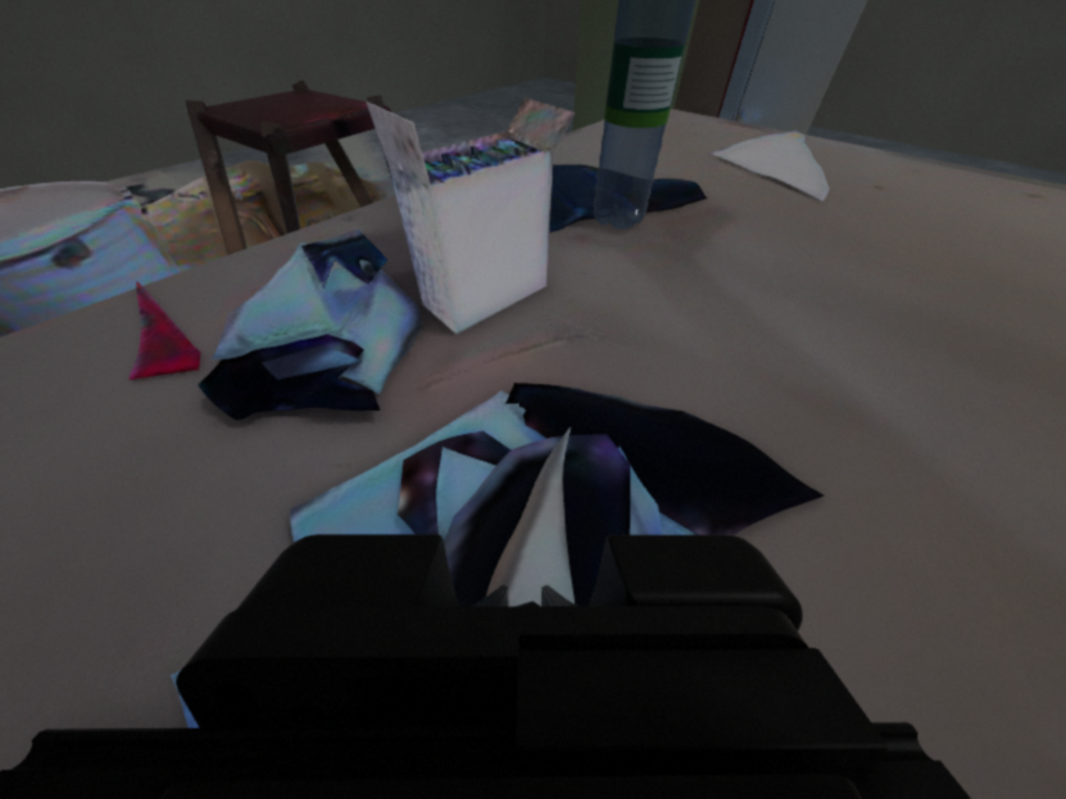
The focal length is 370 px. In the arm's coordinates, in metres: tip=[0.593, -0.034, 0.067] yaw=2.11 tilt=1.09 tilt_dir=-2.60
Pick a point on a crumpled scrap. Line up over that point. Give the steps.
Crumpled scrap: at (369, 318)
Where the gripper would land: (524, 607)
Offset right in the picture: about -0.131 m
Offset up in the picture: about 0.218 m
Picture right, in the arm's axes = (cos(yaw), sin(yaw)) = (cos(2.11), sin(2.11)) = (-0.513, 0.858)
Picture up, in the arm's axes = (-sin(yaw), cos(yaw)) = (-0.858, -0.513)
Move = offset right * picture right + offset up * picture up = -0.131 * (-0.513, 0.858) + 0.218 * (-0.858, -0.513) = (-0.120, -0.224) m
Goal = tip + move = (0.593, -0.034) + (-0.120, -0.224) = (0.473, -0.258) m
Length of the move = sqrt((-0.120)^2 + (-0.224)^2) = 0.254 m
Lined up before moving (within 0.02 m)? 0.254 >= 0.02, so no
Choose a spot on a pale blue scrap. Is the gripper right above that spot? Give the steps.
Pale blue scrap: at (437, 501)
Where the gripper would land: (524, 607)
Offset right in the picture: about -0.048 m
Offset up in the picture: about 0.053 m
Picture right, in the arm's axes = (cos(yaw), sin(yaw)) = (cos(2.11), sin(2.11)) = (-0.513, 0.858)
Picture up, in the arm's axes = (-sin(yaw), cos(yaw)) = (-0.858, -0.513)
Move = offset right * picture right + offset up * picture up = -0.048 * (-0.513, 0.858) + 0.053 * (-0.858, -0.513) = (-0.021, -0.068) m
Goal = tip + move = (0.593, -0.034) + (-0.021, -0.068) = (0.572, -0.102) m
Length of the move = sqrt((-0.021)^2 + (-0.068)^2) = 0.071 m
Lined up (within 0.02 m)? 0.071 >= 0.02, so no
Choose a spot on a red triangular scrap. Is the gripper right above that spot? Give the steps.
Red triangular scrap: at (168, 353)
Where the gripper would land: (524, 607)
Offset right in the picture: about -0.296 m
Offset up in the picture: about 0.195 m
Picture right, in the arm's axes = (cos(yaw), sin(yaw)) = (cos(2.11), sin(2.11)) = (-0.513, 0.858)
Picture up, in the arm's axes = (-sin(yaw), cos(yaw)) = (-0.858, -0.513)
Move = offset right * picture right + offset up * picture up = -0.296 * (-0.513, 0.858) + 0.195 * (-0.858, -0.513) = (-0.015, -0.354) m
Goal = tip + move = (0.593, -0.034) + (-0.015, -0.354) = (0.578, -0.388) m
Length of the move = sqrt((-0.015)^2 + (-0.354)^2) = 0.354 m
Lined up (within 0.02 m)? 0.354 >= 0.02, so no
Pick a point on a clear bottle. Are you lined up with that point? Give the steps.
Clear bottle: at (626, 172)
Where the gripper would land: (524, 607)
Offset right in the picture: about 0.108 m
Offset up in the picture: about 0.407 m
Picture right, in the arm's axes = (cos(yaw), sin(yaw)) = (cos(2.11), sin(2.11)) = (-0.513, 0.858)
Picture up, in the arm's axes = (-sin(yaw), cos(yaw)) = (-0.858, -0.513)
Move = offset right * picture right + offset up * picture up = 0.108 * (-0.513, 0.858) + 0.407 * (-0.858, -0.513) = (-0.405, -0.116) m
Goal = tip + move = (0.593, -0.034) + (-0.405, -0.116) = (0.188, -0.150) m
Length of the move = sqrt((-0.405)^2 + (-0.116)^2) = 0.421 m
Lined up (within 0.02 m)? 0.421 >= 0.02, so no
